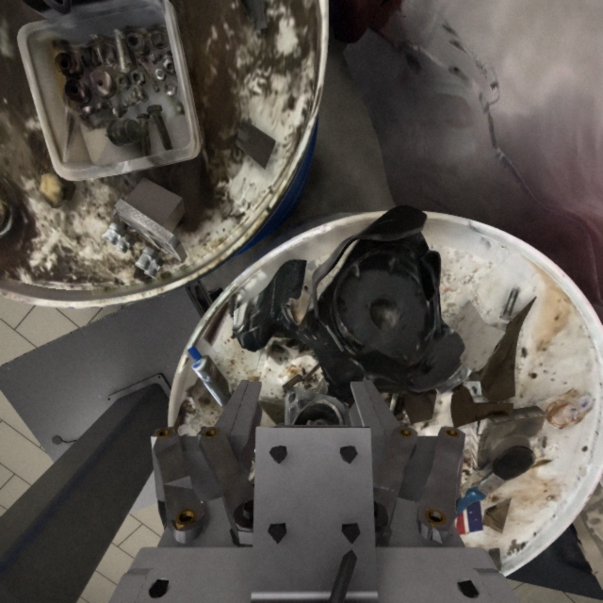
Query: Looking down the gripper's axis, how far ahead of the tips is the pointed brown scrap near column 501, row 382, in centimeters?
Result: 22.6
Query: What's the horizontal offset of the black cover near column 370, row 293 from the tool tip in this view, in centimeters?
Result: right 6.9
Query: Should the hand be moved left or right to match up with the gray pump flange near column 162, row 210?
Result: left
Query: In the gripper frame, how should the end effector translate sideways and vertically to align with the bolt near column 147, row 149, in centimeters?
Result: left 17.0; up 18.5
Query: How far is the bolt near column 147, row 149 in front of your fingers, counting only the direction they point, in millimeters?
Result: 204
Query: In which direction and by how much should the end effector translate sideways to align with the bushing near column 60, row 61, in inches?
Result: left 9.6
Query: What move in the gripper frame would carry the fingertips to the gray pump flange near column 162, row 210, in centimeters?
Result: left 14.5; up 11.9; forward 17.1
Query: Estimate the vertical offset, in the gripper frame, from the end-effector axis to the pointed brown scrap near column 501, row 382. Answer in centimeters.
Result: down 9.5
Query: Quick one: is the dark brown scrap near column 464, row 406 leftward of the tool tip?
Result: no
